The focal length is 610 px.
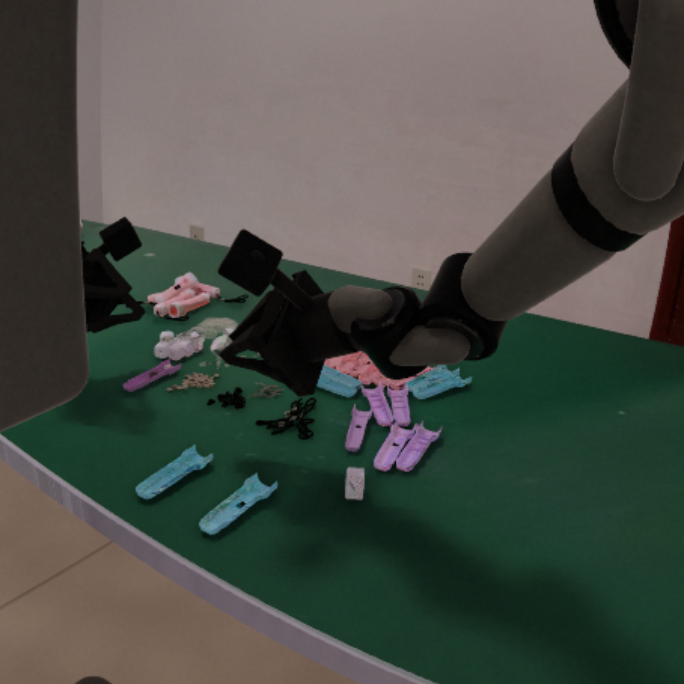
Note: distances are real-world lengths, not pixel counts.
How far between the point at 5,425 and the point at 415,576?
337mm

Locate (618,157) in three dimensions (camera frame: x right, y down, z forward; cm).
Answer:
(12.5, -7.7, 24.6)

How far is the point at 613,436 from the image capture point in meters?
0.696

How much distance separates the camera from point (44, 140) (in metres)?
0.268

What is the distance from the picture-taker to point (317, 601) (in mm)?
448

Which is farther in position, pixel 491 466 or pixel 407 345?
pixel 491 466

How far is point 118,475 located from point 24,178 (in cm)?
37.4

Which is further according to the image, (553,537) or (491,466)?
(491,466)

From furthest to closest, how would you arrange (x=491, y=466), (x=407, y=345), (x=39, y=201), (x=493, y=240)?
(x=491, y=466) > (x=407, y=345) > (x=493, y=240) > (x=39, y=201)

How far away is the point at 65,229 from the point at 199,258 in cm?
99.9

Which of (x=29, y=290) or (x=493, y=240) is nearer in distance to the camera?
(x=29, y=290)

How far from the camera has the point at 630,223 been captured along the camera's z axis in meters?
0.281

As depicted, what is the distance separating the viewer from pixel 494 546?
519 millimetres

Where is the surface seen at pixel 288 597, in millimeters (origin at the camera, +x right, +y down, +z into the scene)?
(-36, 199, 450)

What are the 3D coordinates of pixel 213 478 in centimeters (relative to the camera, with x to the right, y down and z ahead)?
(-12.2, 13.5, 58.3)

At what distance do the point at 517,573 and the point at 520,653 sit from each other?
8.9 centimetres

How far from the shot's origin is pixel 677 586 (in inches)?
18.08

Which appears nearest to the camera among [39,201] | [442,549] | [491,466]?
[39,201]

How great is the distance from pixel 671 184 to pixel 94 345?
0.776 metres

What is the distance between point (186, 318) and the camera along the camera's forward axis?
94.5 centimetres

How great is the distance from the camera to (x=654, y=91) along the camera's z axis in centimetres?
20.5

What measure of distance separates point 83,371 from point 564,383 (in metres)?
0.672

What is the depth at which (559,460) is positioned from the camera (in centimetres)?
64.8
